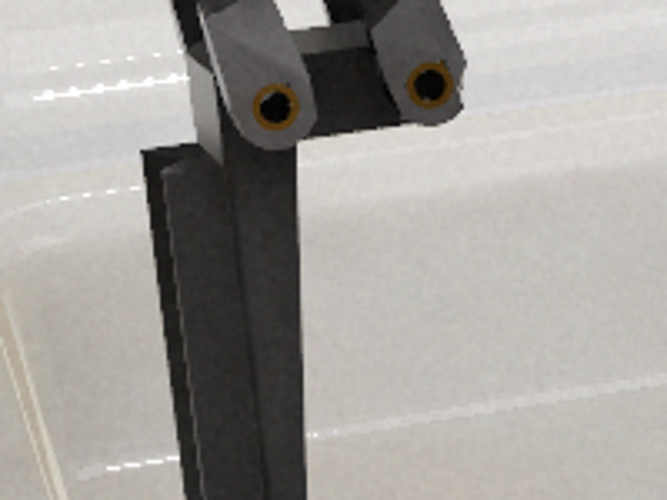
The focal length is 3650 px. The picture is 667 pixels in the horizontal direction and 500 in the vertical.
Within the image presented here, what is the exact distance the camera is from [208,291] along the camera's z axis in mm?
463

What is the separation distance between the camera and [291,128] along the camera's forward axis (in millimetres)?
455

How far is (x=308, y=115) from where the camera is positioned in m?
0.455

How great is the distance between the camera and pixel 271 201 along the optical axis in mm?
461

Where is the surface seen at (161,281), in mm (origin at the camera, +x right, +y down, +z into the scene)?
(-23, 4, 480)

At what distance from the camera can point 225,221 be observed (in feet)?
1.514

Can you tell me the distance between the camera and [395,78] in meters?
0.457

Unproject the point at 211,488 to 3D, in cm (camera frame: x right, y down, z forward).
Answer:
(-1.6, 3.1, 46.7)

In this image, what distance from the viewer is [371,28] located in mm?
455

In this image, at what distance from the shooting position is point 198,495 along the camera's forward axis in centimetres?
48.4

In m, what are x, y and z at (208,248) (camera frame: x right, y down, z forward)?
(-0.016, 0.000, 0.462)

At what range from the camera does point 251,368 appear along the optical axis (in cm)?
46.5
